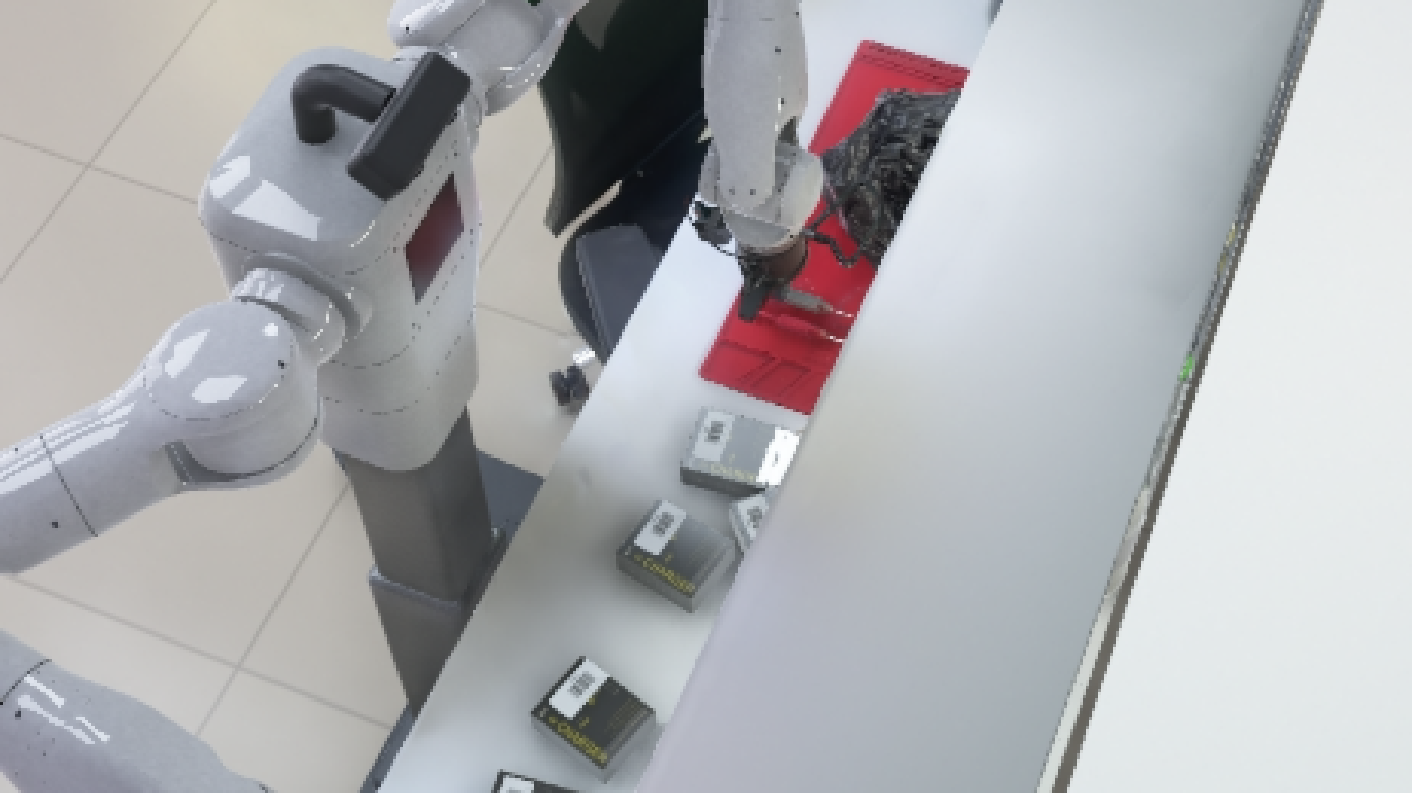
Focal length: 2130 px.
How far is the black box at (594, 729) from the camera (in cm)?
189.3
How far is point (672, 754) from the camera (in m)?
1.446
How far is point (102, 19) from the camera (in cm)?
362.5
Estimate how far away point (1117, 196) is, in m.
1.729
